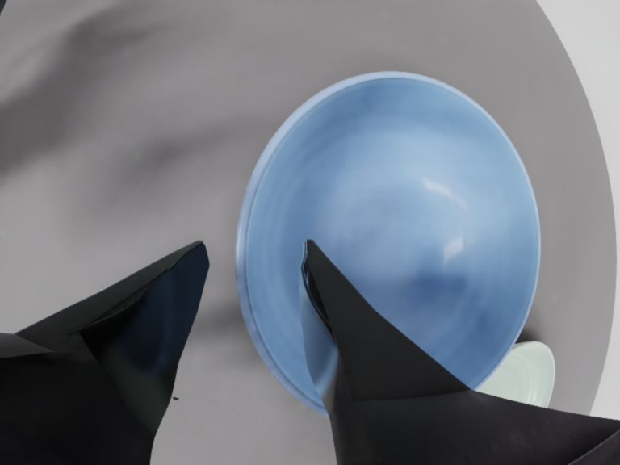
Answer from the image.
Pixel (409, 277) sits 13.8 cm from the camera.
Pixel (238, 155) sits 12.5 cm from the camera.
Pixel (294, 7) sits 13.1 cm from the camera.
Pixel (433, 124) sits 10.7 cm from the camera.
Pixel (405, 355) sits 3.3 cm from the camera.
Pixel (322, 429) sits 13.3 cm from the camera.
